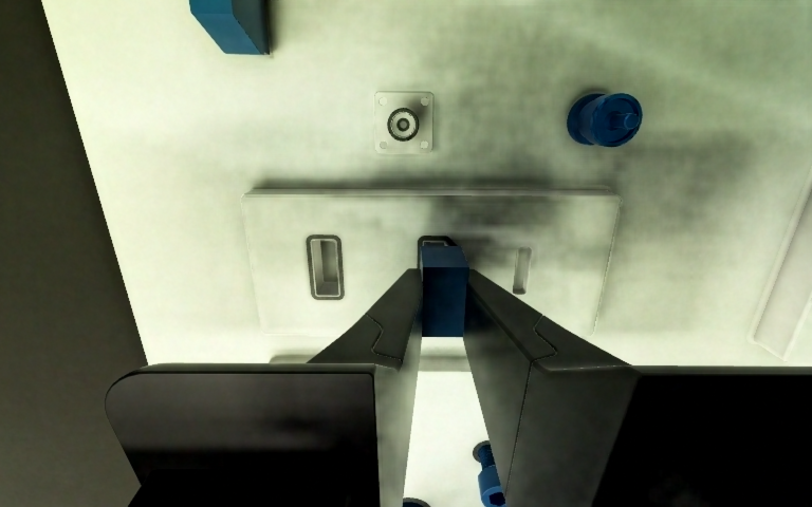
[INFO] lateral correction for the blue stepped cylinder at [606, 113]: right
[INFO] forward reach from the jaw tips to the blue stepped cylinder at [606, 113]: 0.01 m
